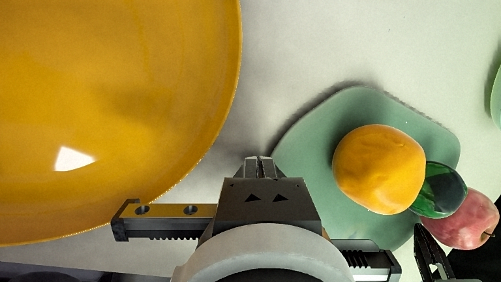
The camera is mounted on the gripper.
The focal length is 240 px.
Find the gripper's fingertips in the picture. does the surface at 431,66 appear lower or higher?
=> In the picture, the surface at 431,66 appears higher than the gripper's fingertips.
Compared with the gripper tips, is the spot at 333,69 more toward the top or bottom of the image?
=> The spot at 333,69 is nearer the top of the image than the gripper tips.
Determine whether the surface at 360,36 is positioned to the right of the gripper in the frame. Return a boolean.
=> true
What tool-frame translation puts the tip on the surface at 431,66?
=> 166 millimeters to the right, 61 millimeters up and 70 millimeters forward to get there.
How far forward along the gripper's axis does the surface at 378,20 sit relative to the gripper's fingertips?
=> It's 36 millimeters.
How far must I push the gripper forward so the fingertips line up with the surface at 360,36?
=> Looks like 30 millimeters.
